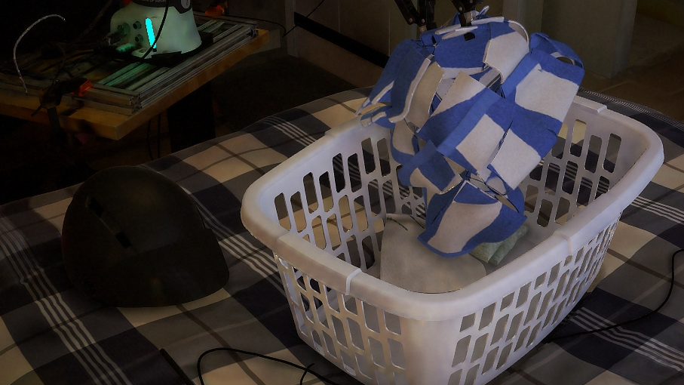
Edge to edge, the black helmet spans 0.2 m.
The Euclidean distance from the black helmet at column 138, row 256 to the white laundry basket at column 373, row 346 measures 0.4 m.
